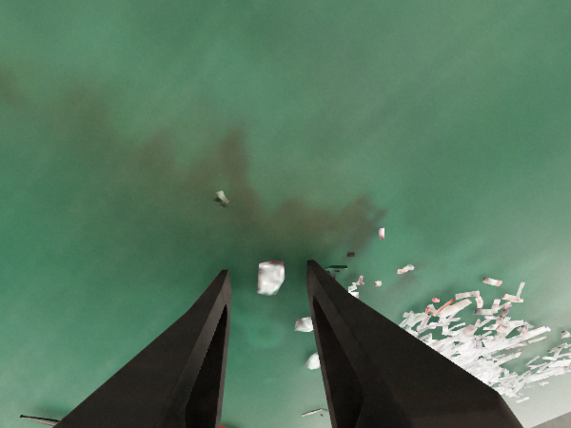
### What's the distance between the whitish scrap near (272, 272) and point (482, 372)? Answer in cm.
15.2 centimeters

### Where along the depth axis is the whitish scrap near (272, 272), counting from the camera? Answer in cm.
11.0 centimeters

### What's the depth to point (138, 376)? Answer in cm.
5.2 centimeters

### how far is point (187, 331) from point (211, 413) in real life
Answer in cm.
3.8 centimeters

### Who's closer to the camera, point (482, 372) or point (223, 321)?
Point (223, 321)

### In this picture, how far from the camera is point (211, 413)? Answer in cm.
8.1 centimeters

